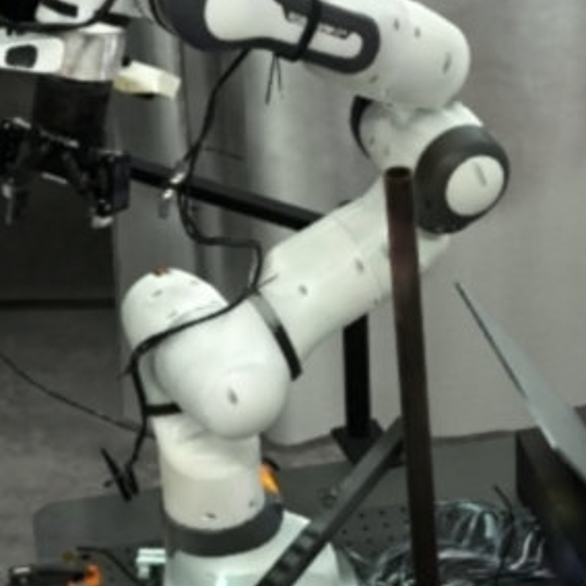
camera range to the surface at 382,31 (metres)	2.74
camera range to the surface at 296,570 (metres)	2.56
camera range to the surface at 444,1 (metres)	4.54
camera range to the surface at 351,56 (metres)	2.69
